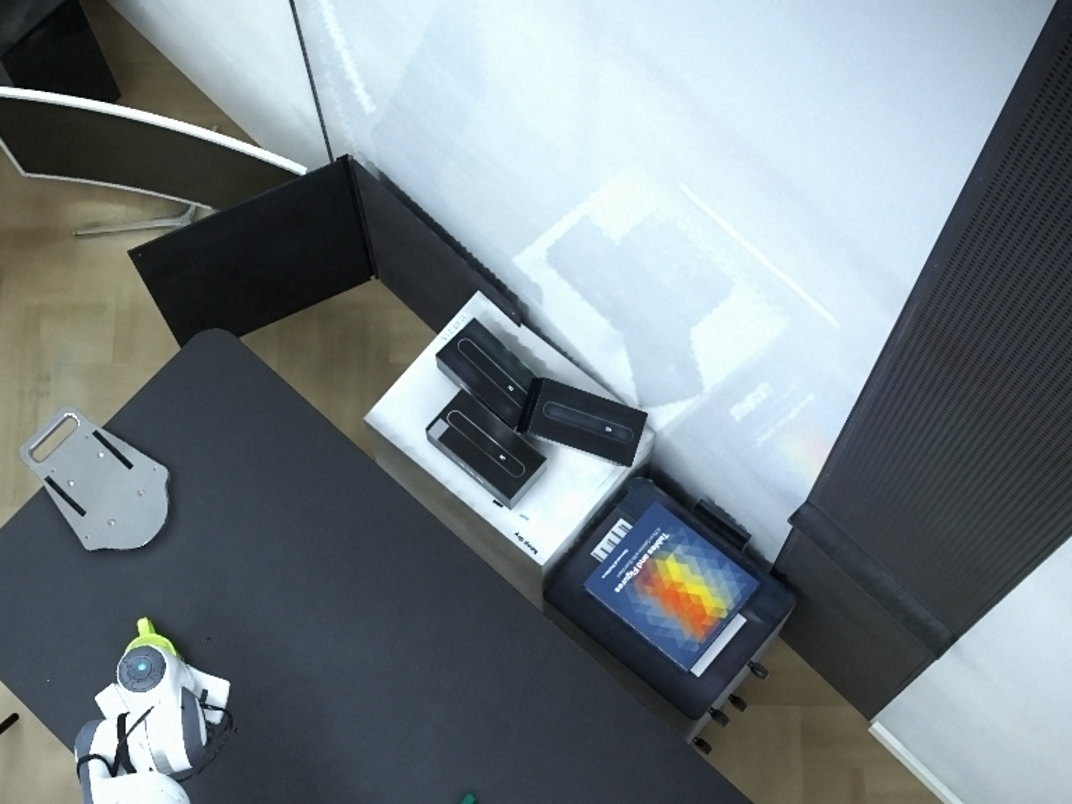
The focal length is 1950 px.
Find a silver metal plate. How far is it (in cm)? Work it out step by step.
Pixel: (127, 496)
Endpoints: (46, 422), (155, 540)
Size in pixels = sqrt((155 - 46)^2 + (540 - 422)^2) = 161 px
Actual size: about 28.8 cm
Depth = focal length * actual size / size in pixels = 1950 * 28.8 / 161 = 348.8 cm
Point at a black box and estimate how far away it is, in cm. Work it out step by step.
Pixel: (473, 344)
Endpoints: (452, 339), (523, 405)
Size in pixels = sqrt((523 - 452)^2 + (405 - 339)^2) = 97 px
Actual size: about 17.8 cm
Depth = focal length * actual size / size in pixels = 1950 * 17.8 / 97 = 357.8 cm
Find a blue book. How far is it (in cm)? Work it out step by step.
Pixel: (676, 616)
Endpoints: (618, 543), (724, 629)
Size in pixels = sqrt((724 - 618)^2 + (629 - 543)^2) = 136 px
Actual size: about 24.0 cm
Depth = focal length * actual size / size in pixels = 1950 * 24.0 / 136 = 344.1 cm
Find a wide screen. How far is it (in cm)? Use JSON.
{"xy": [141, 138], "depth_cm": 391.6}
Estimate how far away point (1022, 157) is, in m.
1.800
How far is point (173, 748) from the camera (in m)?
2.695
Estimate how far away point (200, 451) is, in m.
3.346
